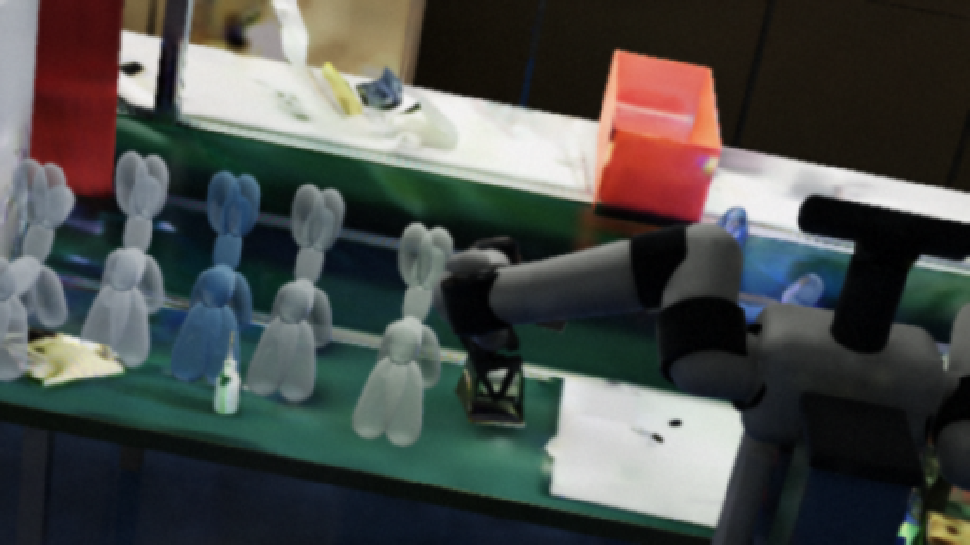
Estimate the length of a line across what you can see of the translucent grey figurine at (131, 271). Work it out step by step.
Actual size ≈ 29.0 cm
Opposite edges: (113, 357), (156, 155)
Apparent size = sqrt((156 - 113)^2 + (357 - 155)^2) = 207 px
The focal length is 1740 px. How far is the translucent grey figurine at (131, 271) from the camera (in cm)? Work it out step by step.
Depth = focal length * actual size / apparent size = 1740 * 29.0 / 207 = 243.8 cm
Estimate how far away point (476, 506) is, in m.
2.317
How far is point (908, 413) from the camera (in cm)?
180.4
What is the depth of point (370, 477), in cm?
231.2
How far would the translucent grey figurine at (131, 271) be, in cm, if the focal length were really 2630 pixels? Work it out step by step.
Depth = focal length * actual size / apparent size = 2630 * 29.0 / 207 = 368.5 cm
